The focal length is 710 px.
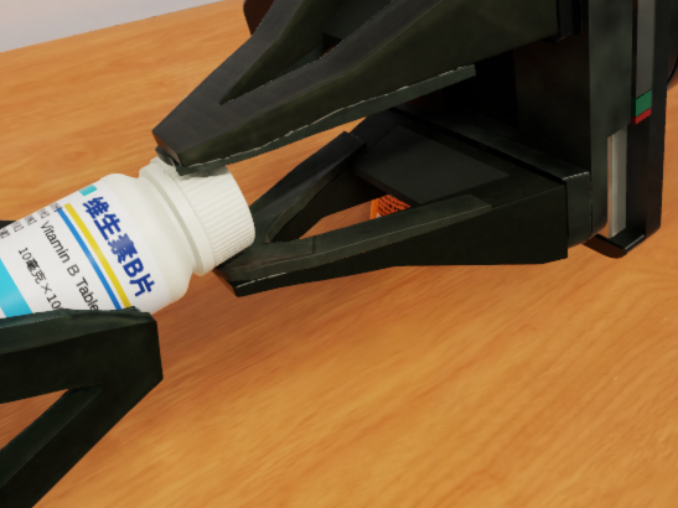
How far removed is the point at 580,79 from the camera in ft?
0.451

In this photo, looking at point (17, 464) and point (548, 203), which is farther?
point (548, 203)

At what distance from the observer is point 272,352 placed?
0.355 m

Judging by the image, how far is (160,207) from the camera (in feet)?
0.419

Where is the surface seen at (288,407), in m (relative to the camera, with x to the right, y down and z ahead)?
(-0.024, 0.071, 0.332)

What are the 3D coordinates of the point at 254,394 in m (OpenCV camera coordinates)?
(-0.040, 0.066, 0.336)

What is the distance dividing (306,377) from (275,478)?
0.180ft

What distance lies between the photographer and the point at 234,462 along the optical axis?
309 millimetres

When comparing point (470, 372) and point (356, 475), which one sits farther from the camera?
point (470, 372)

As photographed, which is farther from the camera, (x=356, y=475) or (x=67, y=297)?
(x=356, y=475)

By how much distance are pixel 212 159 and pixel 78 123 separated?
41.5 cm

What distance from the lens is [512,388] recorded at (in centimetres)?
34.7

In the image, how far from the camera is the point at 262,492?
0.985 feet

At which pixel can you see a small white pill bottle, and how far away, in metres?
[125,222], 0.123 metres

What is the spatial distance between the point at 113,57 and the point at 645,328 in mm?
447

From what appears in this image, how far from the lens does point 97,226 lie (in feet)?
0.399

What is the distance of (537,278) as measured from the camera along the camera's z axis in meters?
0.405

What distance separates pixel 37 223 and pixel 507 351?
28.4 centimetres
